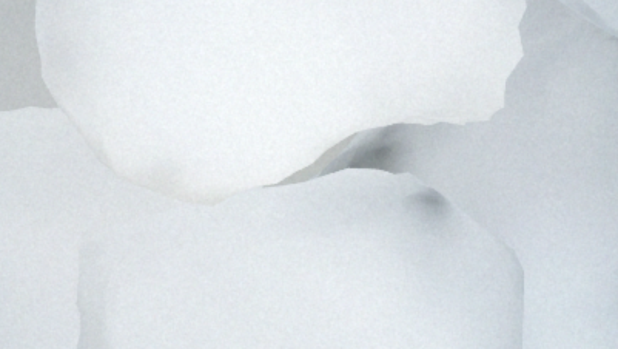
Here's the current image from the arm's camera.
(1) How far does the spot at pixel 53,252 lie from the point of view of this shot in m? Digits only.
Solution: 0.120
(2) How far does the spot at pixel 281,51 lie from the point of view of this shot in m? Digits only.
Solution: 0.100
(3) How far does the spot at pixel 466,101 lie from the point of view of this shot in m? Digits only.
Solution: 0.111
